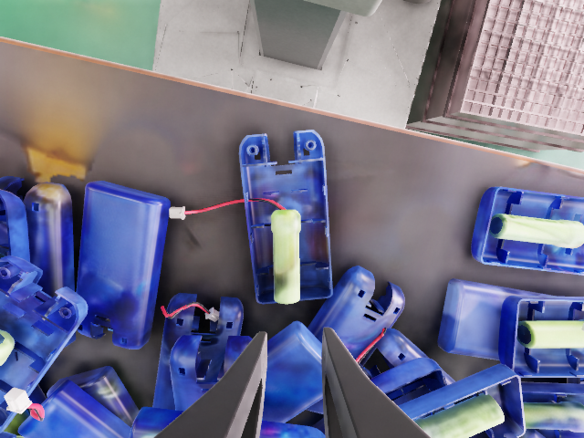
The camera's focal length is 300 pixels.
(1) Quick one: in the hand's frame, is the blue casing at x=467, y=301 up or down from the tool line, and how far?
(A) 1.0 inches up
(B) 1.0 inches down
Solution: B
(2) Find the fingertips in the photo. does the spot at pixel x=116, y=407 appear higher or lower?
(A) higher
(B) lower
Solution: B
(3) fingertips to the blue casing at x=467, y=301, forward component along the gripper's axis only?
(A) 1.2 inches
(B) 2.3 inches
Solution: B
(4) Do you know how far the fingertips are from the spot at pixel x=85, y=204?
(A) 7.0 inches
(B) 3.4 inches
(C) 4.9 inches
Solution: C
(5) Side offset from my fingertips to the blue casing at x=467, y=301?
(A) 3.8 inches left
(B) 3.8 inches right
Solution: B
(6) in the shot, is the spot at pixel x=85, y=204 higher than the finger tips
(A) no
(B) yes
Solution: B
